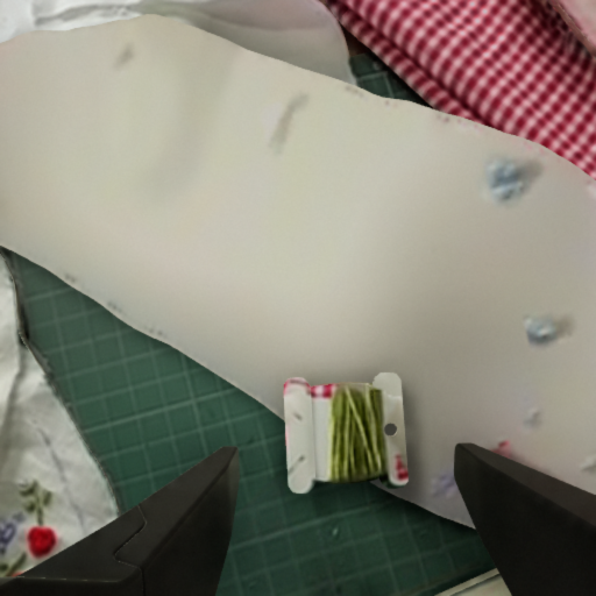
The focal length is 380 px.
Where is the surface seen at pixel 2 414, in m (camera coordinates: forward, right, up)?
(0.127, -0.099, -0.039)

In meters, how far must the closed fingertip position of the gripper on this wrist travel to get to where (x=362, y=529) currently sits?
0.04

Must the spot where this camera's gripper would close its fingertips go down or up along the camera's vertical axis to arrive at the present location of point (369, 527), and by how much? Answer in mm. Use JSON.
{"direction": "down", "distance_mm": 34}

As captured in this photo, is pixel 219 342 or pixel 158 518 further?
pixel 219 342

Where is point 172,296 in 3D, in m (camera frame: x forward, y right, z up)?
(0.134, -0.044, 0.001)

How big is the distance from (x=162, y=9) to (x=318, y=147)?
78 mm

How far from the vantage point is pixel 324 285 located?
5.25 inches

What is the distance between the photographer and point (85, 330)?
136 mm

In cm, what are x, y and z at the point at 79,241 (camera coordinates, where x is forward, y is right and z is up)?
(13.6, -7.8, 2.0)

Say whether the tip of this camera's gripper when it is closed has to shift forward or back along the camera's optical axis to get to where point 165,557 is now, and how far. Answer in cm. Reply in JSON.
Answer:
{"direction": "back", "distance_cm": 4.6}

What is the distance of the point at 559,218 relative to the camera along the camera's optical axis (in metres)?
0.13

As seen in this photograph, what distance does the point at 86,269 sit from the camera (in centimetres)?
13.5

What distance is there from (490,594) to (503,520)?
7.0 centimetres

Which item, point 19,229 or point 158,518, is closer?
point 158,518

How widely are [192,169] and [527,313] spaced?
0.13 m

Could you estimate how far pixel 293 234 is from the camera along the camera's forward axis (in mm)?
135

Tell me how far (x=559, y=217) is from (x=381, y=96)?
0.08 meters

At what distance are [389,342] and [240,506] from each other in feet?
0.25

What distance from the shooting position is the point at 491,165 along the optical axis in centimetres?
13.7

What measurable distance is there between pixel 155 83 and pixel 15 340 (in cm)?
10.4

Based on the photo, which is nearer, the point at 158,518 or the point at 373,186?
the point at 158,518

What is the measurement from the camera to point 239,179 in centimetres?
13.8

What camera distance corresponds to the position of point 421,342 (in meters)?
0.13

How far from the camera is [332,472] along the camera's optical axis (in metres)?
0.12

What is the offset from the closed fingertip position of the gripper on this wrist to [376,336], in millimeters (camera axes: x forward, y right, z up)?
(29, 14, 31)
